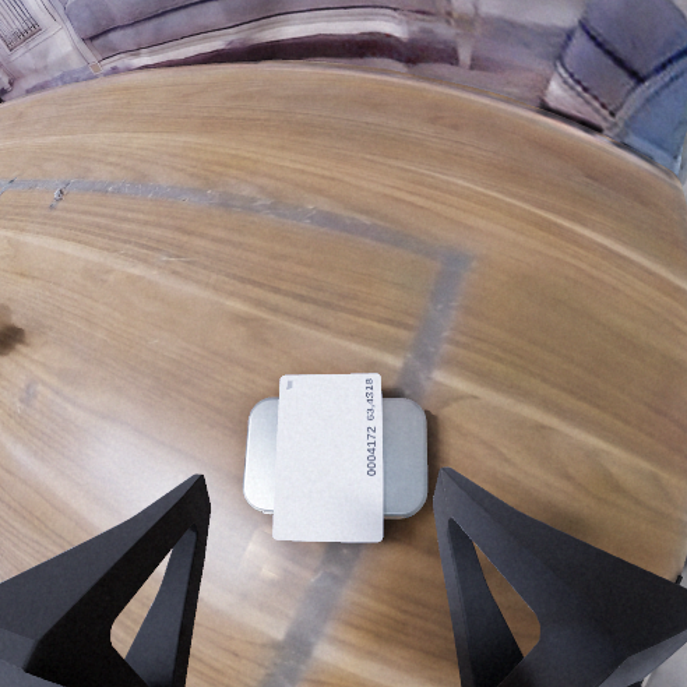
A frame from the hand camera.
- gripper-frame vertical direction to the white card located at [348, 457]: down
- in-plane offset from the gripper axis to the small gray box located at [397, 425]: right by 4 cm, down by 3 cm
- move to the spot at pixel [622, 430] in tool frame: right by 19 cm, down by 4 cm, forward by 8 cm
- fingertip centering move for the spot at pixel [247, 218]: left by 6 cm, up by 6 cm
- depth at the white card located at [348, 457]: 20 cm
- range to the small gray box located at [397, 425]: 20 cm
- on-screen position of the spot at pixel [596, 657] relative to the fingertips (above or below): below
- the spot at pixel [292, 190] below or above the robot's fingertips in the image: above
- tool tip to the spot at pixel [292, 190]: 27 cm
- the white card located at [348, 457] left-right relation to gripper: right
